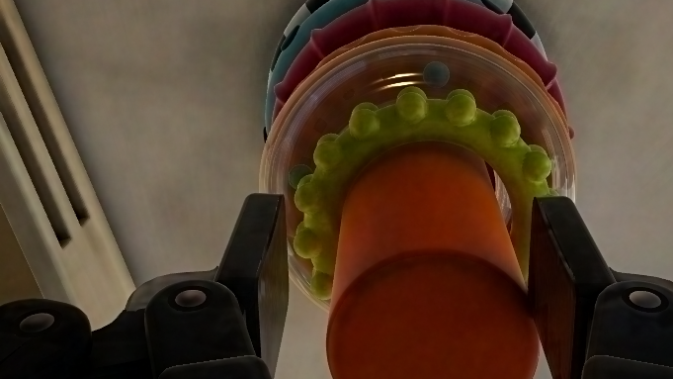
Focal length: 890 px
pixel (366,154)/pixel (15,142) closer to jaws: Pixel (366,154).
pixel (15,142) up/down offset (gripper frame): Down: 1.3 inches.
